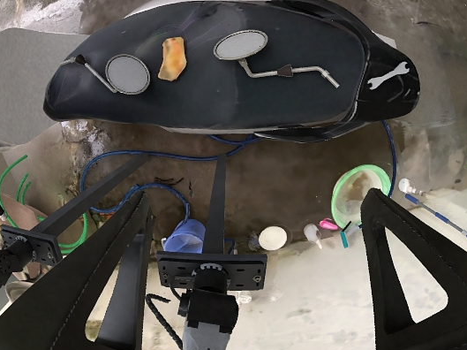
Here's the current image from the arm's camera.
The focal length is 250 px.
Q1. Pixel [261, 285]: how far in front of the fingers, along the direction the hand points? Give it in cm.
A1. 10.8

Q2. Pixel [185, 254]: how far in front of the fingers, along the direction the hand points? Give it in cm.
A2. 15.2

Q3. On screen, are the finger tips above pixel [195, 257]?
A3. yes

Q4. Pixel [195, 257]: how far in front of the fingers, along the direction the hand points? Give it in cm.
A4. 14.7

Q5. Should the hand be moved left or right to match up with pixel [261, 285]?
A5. right

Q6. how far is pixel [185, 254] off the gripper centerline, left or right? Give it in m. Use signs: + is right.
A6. -0.088

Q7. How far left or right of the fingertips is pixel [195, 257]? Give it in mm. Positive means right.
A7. -69

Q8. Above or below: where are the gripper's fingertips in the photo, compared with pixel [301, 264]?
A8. above

